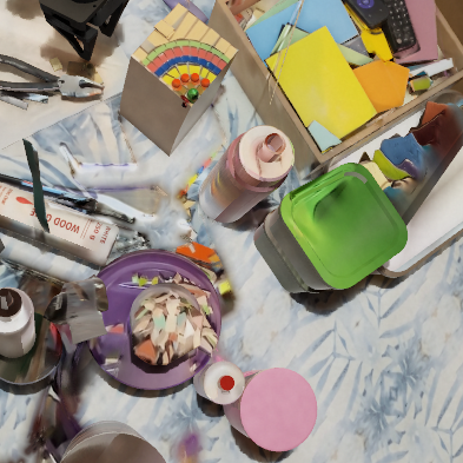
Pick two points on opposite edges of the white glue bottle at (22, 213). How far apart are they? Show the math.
True size ≈ 5.6 cm
Opposite edges: (15, 233), (30, 193)
Size in pixels = √((30 − 15)² + (233 − 193)²) = 43 px
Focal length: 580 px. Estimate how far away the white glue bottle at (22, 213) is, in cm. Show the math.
Distance from the camera = focal length × true size / size in pixels = 580 × 5.6 / 43 = 75.5 cm
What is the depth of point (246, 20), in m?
0.910
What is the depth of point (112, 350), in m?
0.737
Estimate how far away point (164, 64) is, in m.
0.724
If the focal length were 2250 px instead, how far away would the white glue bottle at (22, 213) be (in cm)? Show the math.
Distance from the camera = focal length × true size / size in pixels = 2250 × 5.6 / 43 = 293.0 cm
